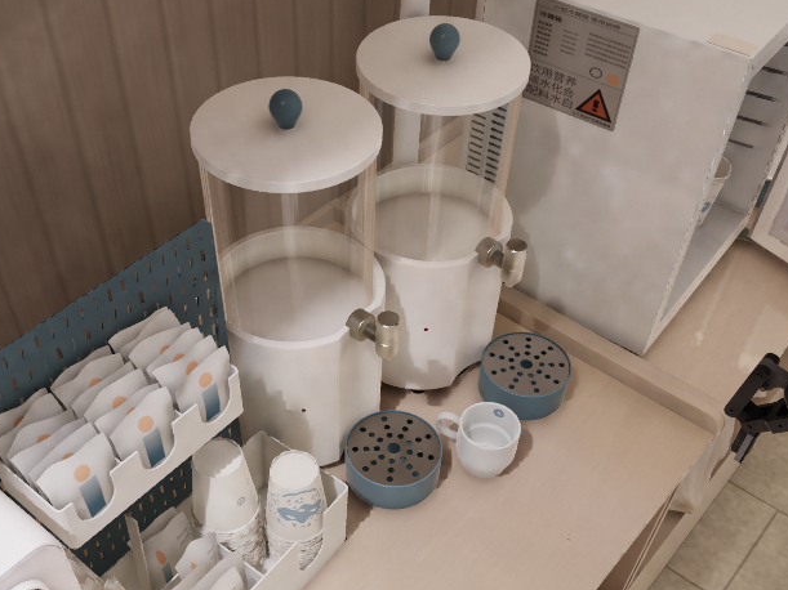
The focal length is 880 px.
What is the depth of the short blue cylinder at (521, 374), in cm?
114.7
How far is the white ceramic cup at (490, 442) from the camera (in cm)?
106.9
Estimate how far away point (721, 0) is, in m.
0.986
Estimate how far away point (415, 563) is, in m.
1.029
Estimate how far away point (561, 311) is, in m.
1.281
